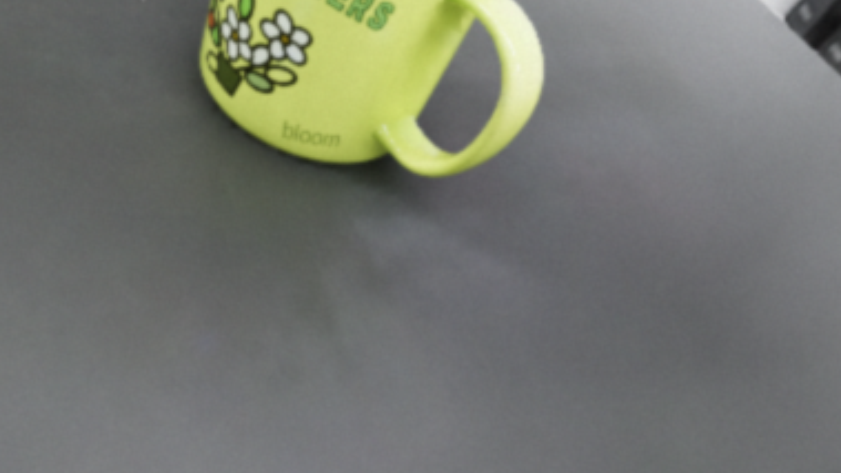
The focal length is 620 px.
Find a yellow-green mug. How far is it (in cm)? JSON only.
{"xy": [309, 78], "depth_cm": 19.1}
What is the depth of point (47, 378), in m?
0.141
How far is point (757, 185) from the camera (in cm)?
36.3
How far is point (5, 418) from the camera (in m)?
0.133
